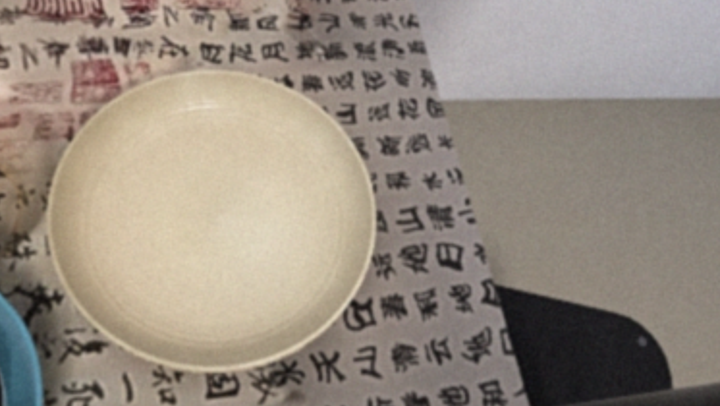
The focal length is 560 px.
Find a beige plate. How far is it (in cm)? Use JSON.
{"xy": [244, 211], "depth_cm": 36.2}
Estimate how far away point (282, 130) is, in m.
0.391
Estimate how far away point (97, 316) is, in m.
0.299
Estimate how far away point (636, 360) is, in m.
0.734
